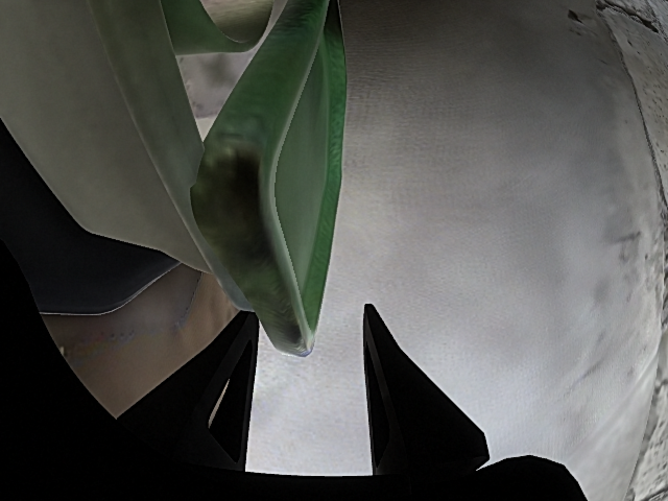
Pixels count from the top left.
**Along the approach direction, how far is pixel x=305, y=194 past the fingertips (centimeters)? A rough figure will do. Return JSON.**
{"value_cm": 3}

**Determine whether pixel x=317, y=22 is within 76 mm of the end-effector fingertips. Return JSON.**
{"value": false}

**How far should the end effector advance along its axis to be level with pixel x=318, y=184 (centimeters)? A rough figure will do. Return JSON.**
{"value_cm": 6}

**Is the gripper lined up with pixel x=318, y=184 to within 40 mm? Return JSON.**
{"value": true}

